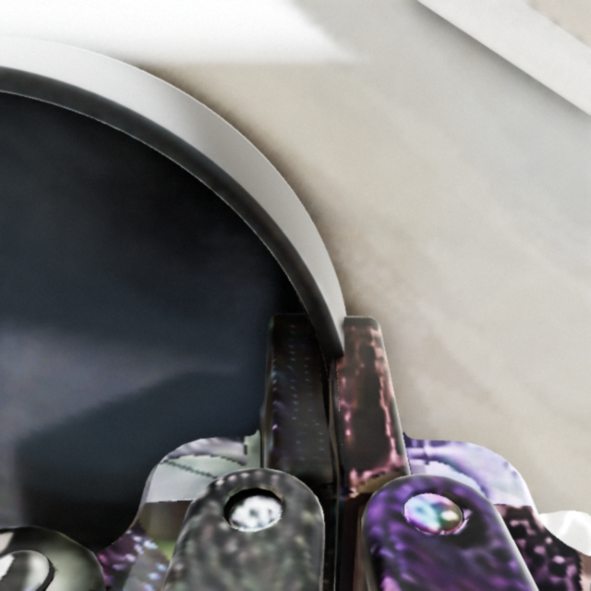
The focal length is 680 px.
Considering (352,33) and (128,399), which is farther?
(128,399)

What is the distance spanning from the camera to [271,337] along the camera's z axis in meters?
0.090

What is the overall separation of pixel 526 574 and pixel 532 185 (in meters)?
0.065

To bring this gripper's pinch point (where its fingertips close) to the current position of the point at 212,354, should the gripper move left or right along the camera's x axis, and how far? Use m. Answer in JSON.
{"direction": "left", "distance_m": 0.017}

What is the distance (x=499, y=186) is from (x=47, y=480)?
0.295 feet

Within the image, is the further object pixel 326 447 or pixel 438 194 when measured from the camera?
pixel 438 194

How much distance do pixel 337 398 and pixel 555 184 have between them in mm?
50

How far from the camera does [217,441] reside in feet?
0.240

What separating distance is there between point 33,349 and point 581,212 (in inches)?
3.44

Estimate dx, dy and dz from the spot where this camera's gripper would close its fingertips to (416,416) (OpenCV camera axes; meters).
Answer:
(0.017, 0.010, 0.015)

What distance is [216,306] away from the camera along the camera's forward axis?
0.105 metres

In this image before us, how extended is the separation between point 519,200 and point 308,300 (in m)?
0.040

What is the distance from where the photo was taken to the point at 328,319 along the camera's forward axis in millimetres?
83

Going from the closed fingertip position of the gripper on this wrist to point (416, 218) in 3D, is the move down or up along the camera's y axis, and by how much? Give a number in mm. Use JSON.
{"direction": "up", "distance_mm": 23}

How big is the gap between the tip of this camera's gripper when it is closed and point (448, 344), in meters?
0.023

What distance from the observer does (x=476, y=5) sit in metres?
0.058

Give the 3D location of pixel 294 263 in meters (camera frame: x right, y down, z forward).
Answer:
(0.000, -0.004, 0.080)

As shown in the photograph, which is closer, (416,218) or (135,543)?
(135,543)

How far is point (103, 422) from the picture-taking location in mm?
114

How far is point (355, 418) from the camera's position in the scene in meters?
0.073

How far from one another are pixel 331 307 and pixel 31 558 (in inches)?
1.79

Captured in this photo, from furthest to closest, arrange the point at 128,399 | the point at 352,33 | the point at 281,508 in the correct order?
the point at 128,399 > the point at 352,33 > the point at 281,508

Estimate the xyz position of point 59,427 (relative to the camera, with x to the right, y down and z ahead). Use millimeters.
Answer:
(-40, 22, 114)

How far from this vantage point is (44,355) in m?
0.109

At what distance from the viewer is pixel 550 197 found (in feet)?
0.332

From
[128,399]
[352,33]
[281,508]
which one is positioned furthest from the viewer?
[128,399]

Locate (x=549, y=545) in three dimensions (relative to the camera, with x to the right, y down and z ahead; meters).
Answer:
(0.023, 0.022, 0.061)
